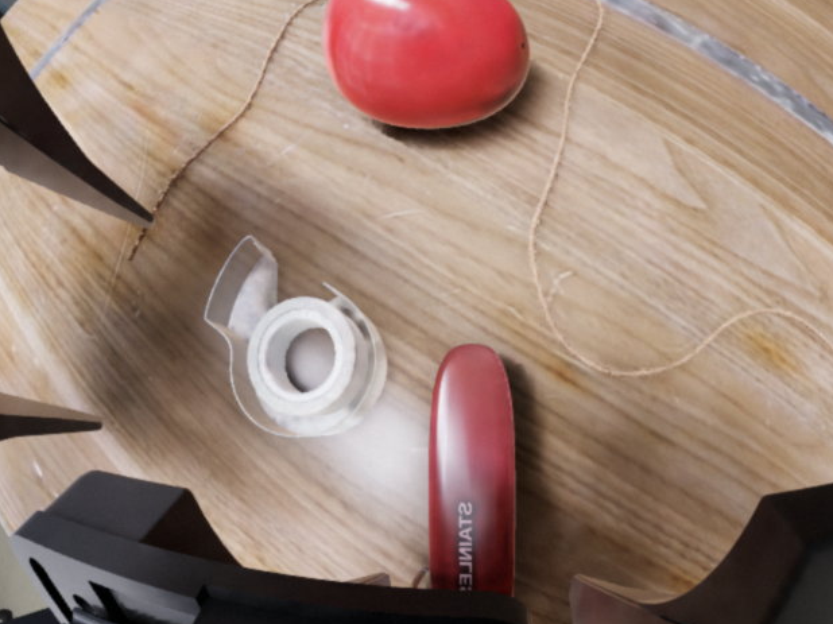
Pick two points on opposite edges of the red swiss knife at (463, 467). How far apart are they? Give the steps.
Real size ≈ 2.8 cm
Opposite edges: (428, 464), (514, 472)
Size in the image = √((514 - 428)² + (472 - 464)²) = 86 px
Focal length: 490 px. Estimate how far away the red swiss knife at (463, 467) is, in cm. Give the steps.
Depth = focal length · real size / size in the image = 490 · 2.8 / 86 = 16.0 cm
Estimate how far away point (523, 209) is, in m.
0.201
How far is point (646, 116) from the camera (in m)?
0.210
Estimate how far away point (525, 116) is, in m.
0.211
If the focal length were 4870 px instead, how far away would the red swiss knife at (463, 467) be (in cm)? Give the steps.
Depth = focal length · real size / size in the image = 4870 · 2.8 / 86 = 158.6 cm
